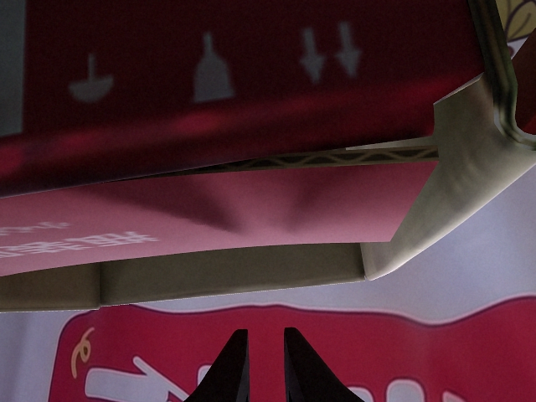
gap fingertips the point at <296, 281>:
8.8 inches
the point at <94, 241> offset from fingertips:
left by 1.7 inches, up by 1.0 inches, forward by 0.5 inches
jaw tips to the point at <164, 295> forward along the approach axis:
8.2 inches
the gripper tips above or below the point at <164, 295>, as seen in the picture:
below
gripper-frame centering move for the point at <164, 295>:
left by 2.9 inches, down by 5.0 inches
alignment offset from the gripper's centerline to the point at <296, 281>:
right by 1.1 inches, down by 4.2 inches
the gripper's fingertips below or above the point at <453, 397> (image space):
above
